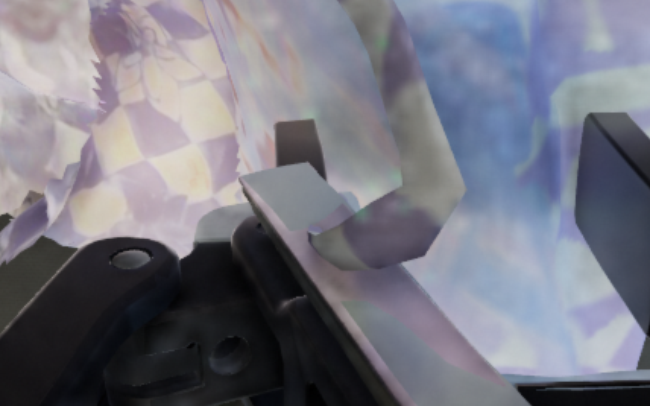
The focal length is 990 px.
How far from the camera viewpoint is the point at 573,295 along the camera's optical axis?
193 mm

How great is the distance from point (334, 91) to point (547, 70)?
0.119ft

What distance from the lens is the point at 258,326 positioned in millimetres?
125

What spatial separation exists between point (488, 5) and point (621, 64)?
1.39 inches

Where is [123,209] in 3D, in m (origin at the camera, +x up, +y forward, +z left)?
(-0.002, 0.265, 0.055)

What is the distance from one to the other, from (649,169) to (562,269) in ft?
0.141

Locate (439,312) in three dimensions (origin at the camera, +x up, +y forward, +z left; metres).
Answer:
(-0.010, 0.096, -0.011)

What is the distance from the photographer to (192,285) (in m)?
0.125

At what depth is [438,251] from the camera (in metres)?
0.182

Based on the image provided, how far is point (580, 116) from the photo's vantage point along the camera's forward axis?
0.182m

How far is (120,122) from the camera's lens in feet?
0.827

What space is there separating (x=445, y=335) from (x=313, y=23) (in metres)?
0.084

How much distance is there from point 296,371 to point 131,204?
0.166 metres

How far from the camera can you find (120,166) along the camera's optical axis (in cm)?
25.7

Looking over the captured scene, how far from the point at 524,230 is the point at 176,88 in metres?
0.103

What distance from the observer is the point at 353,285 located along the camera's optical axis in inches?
3.95

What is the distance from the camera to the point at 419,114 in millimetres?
91

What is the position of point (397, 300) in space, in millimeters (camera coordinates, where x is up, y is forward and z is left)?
(-10, 98, -7)
